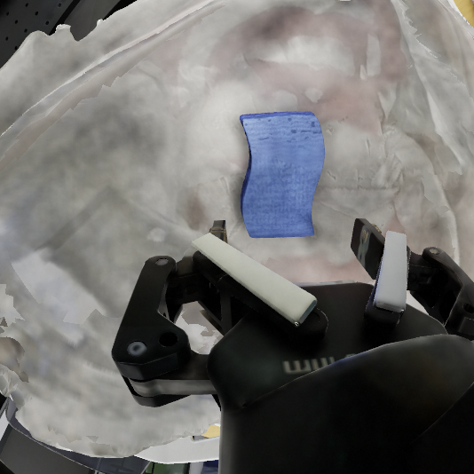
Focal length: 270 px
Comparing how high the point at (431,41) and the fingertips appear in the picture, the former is higher.
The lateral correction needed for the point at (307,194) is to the right.
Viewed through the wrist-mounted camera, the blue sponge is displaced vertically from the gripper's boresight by 0.028 m up.
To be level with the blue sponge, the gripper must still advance 0.062 m.
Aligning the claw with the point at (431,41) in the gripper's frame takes 0.100 m to the right and 0.139 m up.
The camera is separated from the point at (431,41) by 0.114 m.
